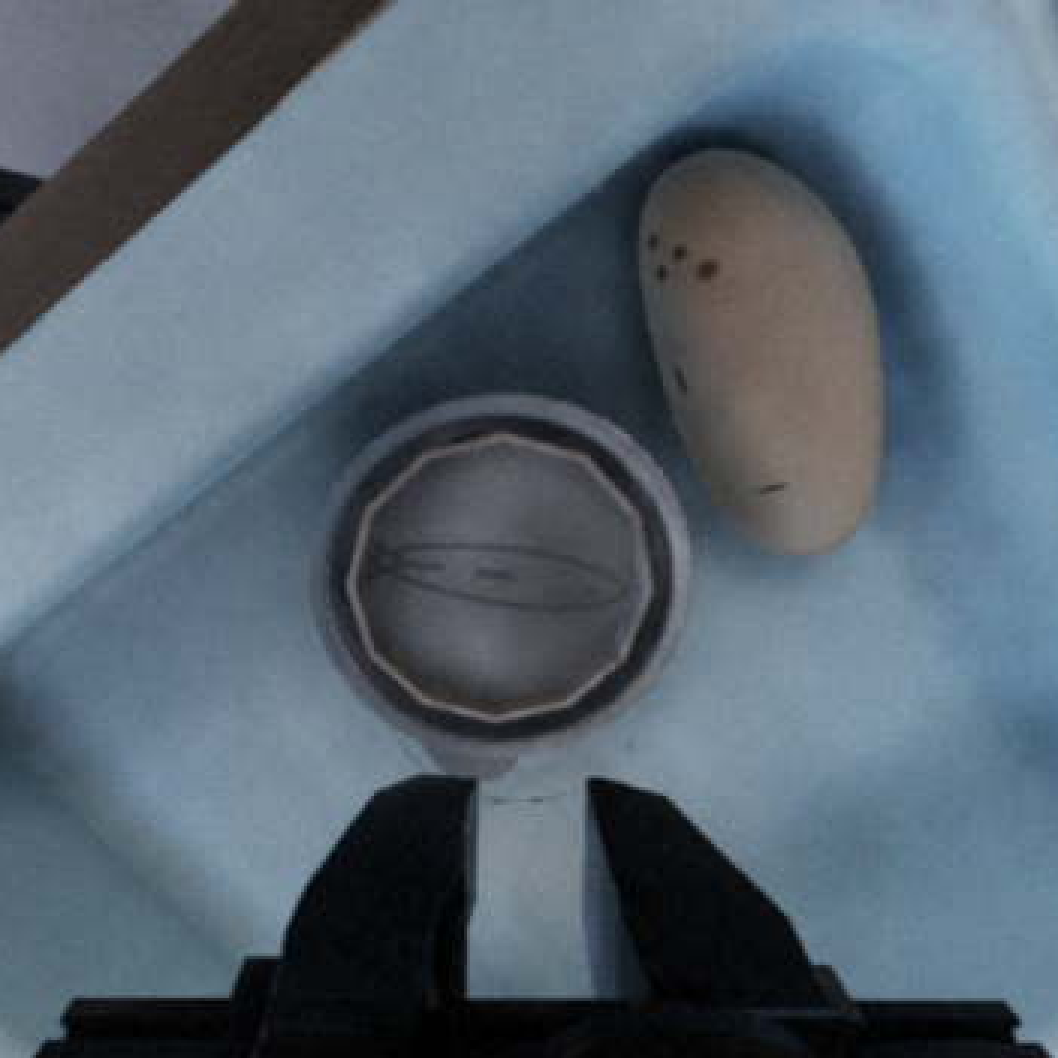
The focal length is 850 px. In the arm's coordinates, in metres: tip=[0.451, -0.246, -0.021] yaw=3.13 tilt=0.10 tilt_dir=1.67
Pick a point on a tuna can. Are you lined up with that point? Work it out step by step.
Tuna can: at (637, 601)
Spot straight below the gripper: (510, 712)
Gap right in the image ~ 0.022 m
Gap up in the image ~ 0.024 m
Image right, in the arm's axes = (cos(yaw), sin(yaw)) = (cos(3.13), sin(3.13)) = (-1.000, 0.012)
Image up, in the arm's axes = (-sin(yaw), cos(yaw)) = (-0.012, -1.000)
Move = gap right * image right + gap up * image up = 0.022 * (-1.000, 0.012) + 0.024 * (-0.012, -1.000) = (-0.022, -0.024) m
Goal = tip + move = (0.451, -0.246) + (-0.022, -0.024) = (0.429, -0.270) m
Distance to move = sqrt((-0.022)**2 + (-0.024)**2) = 0.033 m
Lined up (within 0.02 m)? 0.033 >= 0.02, so no
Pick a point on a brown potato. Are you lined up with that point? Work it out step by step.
Brown potato: at (764, 354)
Spot straight below the gripper: (510, 712)
Gap right in the image ~ 0.037 m
Gap up in the image ~ 0.066 m
Image right, in the arm's axes = (cos(yaw), sin(yaw)) = (cos(3.13), sin(3.13)) = (-1.000, 0.012)
Image up, in the arm's axes = (-sin(yaw), cos(yaw)) = (-0.012, -1.000)
Move = gap right * image right + gap up * image up = 0.037 * (-1.000, 0.012) + 0.066 * (-0.012, -1.000) = (-0.038, -0.066) m
Goal = tip + move = (0.451, -0.246) + (-0.038, -0.066) = (0.413, -0.312) m
Distance to move = sqrt((-0.038)**2 + (-0.066)**2) = 0.076 m
Lined up (within 0.02 m)? 0.076 >= 0.02, so no
